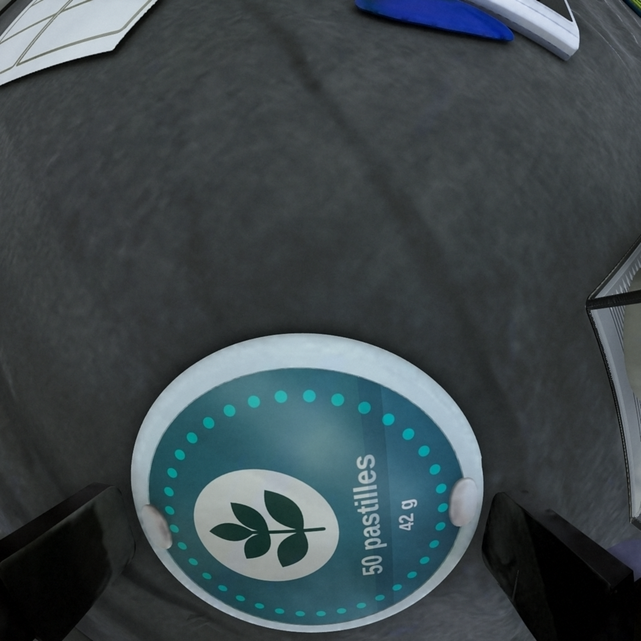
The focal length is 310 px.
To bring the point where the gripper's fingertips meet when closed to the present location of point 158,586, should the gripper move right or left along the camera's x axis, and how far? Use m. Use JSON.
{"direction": "left", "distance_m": 0.050}

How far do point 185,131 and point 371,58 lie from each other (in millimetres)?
65

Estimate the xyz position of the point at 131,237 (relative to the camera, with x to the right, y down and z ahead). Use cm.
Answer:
(-5.3, -2.3, 7.5)

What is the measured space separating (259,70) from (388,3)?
0.060 m

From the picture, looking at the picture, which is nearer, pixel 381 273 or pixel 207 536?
pixel 207 536

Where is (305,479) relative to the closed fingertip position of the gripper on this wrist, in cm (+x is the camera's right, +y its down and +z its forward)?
(0.1, -1.9, -1.3)

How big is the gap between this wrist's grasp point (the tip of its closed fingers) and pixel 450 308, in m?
0.064

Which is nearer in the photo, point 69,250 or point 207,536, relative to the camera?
point 207,536

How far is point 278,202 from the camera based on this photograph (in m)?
0.075

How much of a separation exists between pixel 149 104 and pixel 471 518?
14.7cm

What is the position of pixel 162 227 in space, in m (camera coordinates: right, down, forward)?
(-0.042, -0.025, 0.074)

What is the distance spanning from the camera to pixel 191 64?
7.7 centimetres

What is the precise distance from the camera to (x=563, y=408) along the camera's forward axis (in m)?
0.073

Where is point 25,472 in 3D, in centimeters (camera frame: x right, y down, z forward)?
(-10.7, 5.5, 6.7)

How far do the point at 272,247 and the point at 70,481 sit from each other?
4.08 inches

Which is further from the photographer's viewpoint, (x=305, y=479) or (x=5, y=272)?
(x=5, y=272)

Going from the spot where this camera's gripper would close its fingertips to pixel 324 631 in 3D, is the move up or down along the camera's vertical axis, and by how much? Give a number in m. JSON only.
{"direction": "down", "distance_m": 0.030}

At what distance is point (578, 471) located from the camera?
7.3cm

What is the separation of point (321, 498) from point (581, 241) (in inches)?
4.18

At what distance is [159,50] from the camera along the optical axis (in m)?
0.079

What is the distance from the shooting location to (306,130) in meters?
0.076

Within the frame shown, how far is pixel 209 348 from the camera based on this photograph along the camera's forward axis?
0.243ft

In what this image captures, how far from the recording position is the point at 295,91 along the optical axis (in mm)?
76

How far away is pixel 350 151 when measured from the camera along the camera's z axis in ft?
0.248

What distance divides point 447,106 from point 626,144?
102 millimetres
